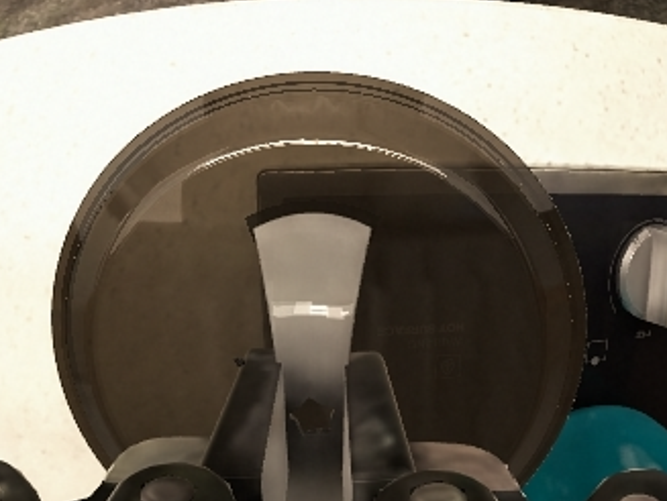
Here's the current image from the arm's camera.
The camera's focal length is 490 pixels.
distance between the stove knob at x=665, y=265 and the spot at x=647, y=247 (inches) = 0.5
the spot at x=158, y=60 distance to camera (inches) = 6.8
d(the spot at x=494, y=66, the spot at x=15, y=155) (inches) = 8.0
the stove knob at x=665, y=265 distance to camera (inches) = 6.5
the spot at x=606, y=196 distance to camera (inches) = 6.9
